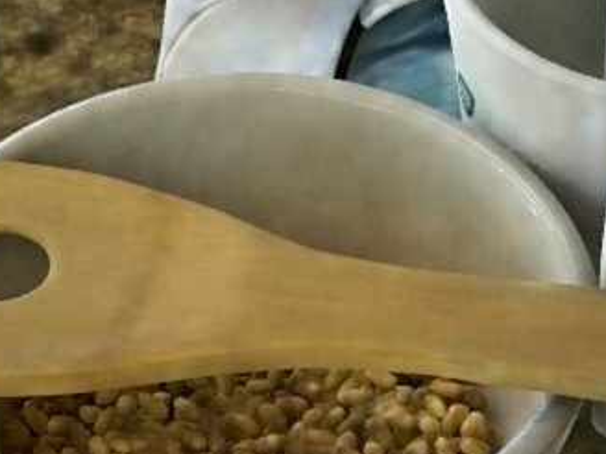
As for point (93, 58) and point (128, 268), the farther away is point (93, 58).
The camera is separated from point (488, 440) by 0.792 meters.
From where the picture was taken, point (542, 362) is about 0.740 meters away.
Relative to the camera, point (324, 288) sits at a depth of 0.757 meters.
